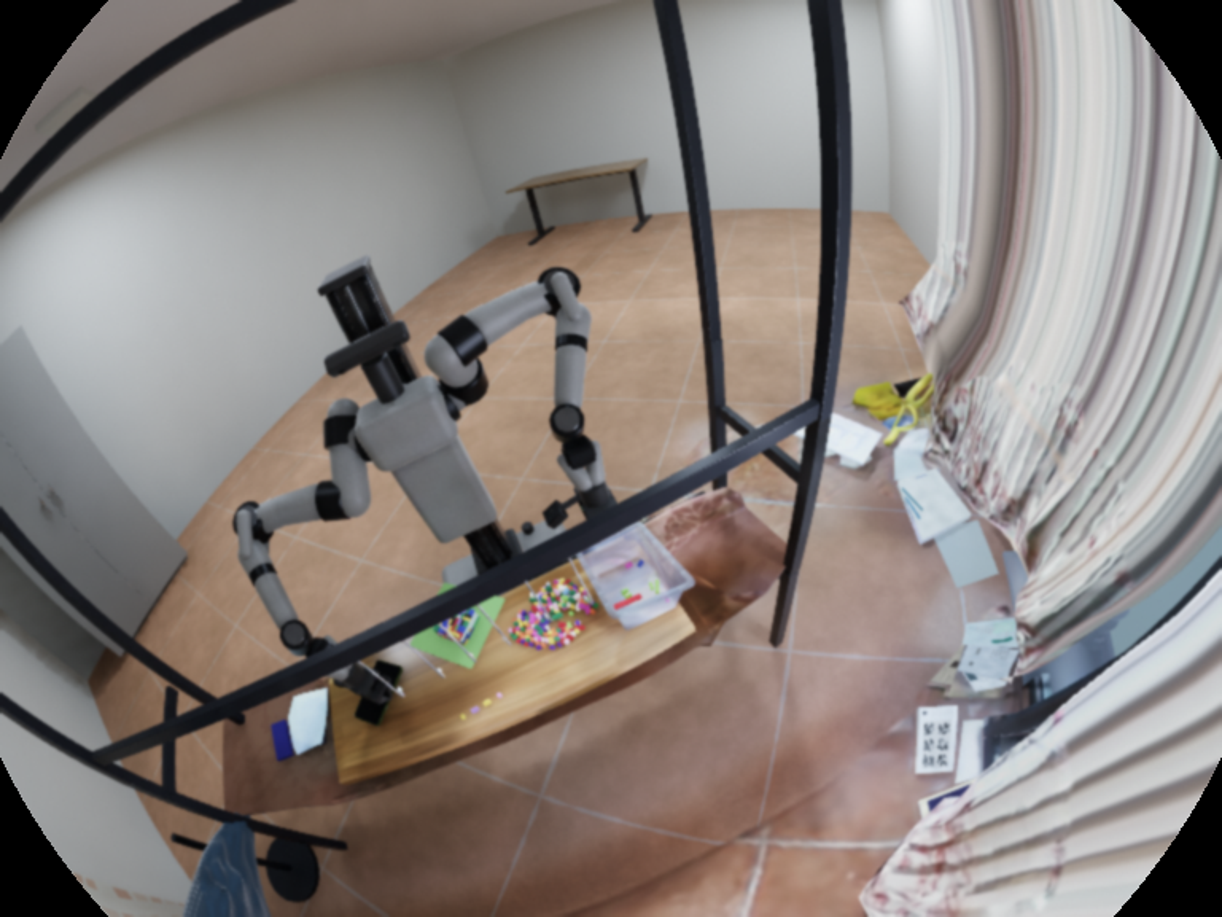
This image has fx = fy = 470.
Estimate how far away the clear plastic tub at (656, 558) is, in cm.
95.1
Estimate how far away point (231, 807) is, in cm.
69.6
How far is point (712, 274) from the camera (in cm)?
84.1
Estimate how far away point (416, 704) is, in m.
0.897
